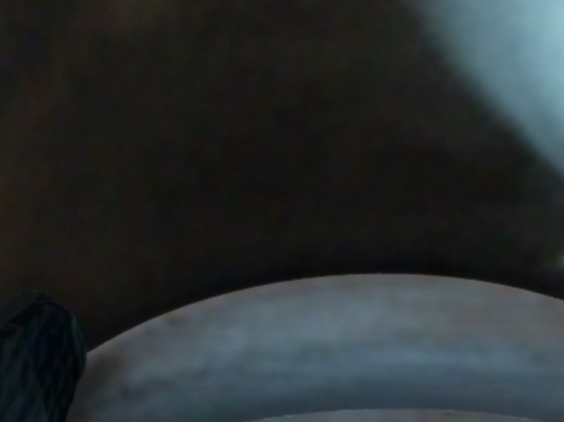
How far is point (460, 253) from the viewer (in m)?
0.11

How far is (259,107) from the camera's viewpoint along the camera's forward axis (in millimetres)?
97

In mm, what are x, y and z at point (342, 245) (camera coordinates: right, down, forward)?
(10, 5, 111)

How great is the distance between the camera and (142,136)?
0.10 m

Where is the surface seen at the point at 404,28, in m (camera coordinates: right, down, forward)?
(0.016, -0.024, 0.088)

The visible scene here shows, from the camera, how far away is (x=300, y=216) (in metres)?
0.11

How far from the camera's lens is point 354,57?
0.300 ft

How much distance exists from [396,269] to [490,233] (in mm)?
16

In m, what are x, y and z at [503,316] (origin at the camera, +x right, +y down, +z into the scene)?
(0.031, 0.014, 0.093)

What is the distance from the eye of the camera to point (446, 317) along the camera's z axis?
92 millimetres

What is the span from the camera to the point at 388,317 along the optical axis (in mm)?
93

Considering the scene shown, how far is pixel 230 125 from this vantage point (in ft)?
0.33

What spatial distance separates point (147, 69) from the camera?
0.312 ft
